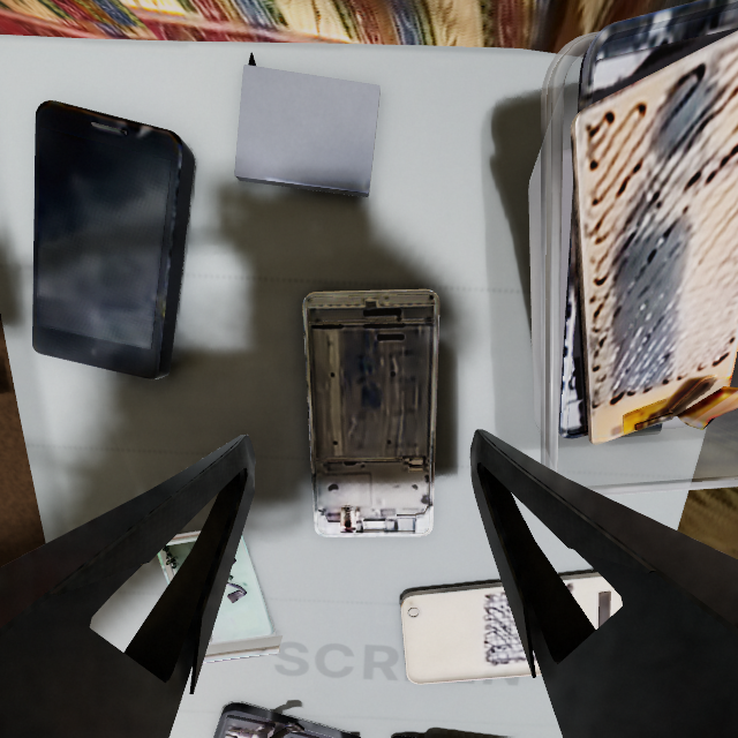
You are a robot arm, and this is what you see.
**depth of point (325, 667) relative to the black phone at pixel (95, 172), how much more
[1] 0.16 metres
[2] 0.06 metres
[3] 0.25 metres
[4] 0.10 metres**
[2] 0.06 metres

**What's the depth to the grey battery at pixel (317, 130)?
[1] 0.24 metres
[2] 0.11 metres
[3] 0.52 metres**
[2] 0.11 metres

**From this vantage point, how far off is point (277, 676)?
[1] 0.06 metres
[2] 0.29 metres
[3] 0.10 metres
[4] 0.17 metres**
[4] 0.17 metres

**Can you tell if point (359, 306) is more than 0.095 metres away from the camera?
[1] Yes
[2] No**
[1] Yes

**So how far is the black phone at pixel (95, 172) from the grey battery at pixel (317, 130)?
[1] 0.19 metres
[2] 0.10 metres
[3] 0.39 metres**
[2] 0.10 metres

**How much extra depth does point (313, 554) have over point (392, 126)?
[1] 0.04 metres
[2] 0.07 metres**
[1] 0.04 metres

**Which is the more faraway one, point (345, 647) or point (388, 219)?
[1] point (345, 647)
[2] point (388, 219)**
[1] point (345, 647)

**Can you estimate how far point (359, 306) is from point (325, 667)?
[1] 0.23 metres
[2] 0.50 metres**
[1] 0.23 metres

